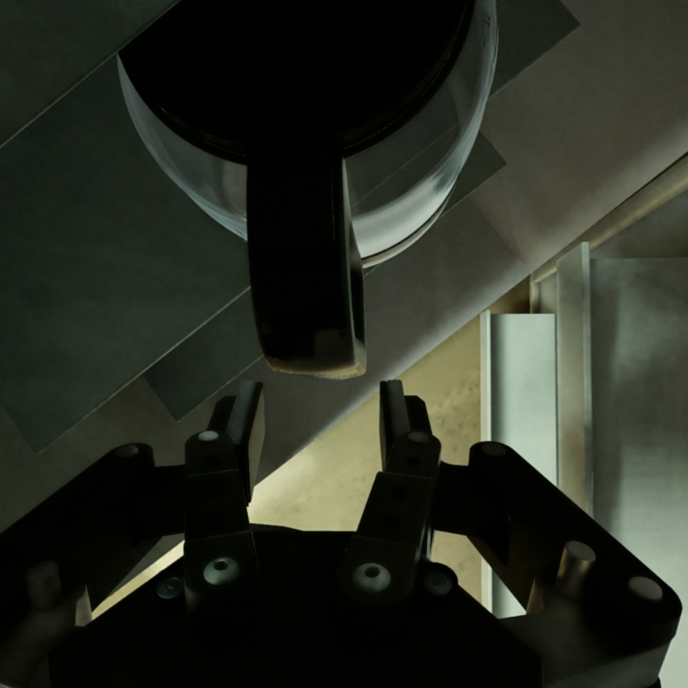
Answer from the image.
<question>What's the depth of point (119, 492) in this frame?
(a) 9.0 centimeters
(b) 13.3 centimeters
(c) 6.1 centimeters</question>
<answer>(b) 13.3 centimeters</answer>
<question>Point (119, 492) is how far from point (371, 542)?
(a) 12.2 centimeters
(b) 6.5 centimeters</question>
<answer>(b) 6.5 centimeters</answer>
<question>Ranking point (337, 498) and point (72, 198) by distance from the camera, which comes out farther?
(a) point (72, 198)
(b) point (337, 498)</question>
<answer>(b) point (337, 498)</answer>
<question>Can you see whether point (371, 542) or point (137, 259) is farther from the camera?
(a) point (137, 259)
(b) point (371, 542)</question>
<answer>(a) point (137, 259)</answer>
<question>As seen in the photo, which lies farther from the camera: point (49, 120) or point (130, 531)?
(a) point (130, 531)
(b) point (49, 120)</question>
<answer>(b) point (49, 120)</answer>
